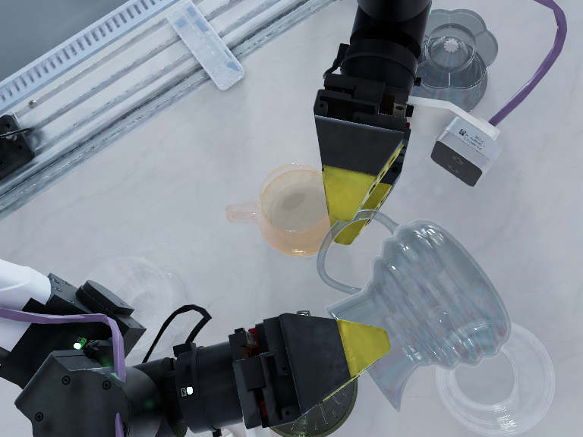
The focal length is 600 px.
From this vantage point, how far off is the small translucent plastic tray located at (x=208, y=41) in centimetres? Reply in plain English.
Roughly 75.1 cm.

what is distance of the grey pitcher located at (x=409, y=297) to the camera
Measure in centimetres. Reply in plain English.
The grey pitcher located at (x=409, y=297) sits about 37.9 cm away.

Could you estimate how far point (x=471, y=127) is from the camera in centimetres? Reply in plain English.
Around 42.1 cm.

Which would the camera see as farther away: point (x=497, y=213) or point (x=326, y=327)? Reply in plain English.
Point (x=497, y=213) is further.

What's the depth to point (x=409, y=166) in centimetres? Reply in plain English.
The camera is 70.5 cm from point (x=409, y=166).

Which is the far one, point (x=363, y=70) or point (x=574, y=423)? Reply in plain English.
Farther: point (x=574, y=423)

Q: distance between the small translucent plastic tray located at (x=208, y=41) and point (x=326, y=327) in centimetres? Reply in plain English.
They're about 49.7 cm apart.

